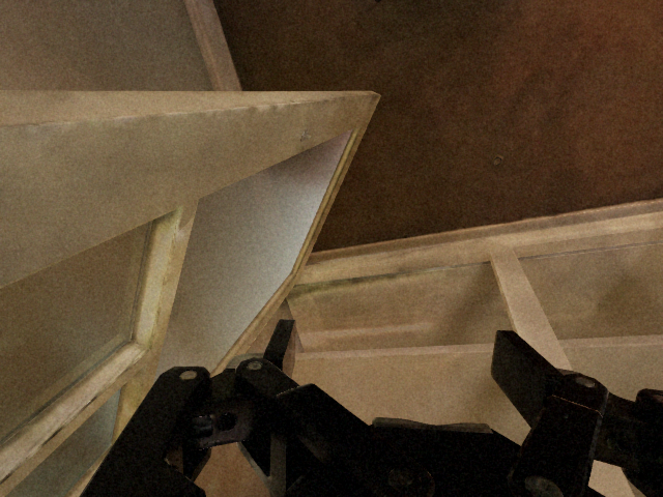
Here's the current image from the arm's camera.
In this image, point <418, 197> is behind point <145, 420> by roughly 0.770 m.
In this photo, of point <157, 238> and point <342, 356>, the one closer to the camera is point <157, 238>.
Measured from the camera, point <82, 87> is 0.509 m away.
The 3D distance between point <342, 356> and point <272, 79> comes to 0.641 m.
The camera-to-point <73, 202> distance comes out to 0.122 m.
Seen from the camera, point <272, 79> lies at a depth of 0.834 m.
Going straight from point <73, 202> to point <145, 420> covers 0.081 m.
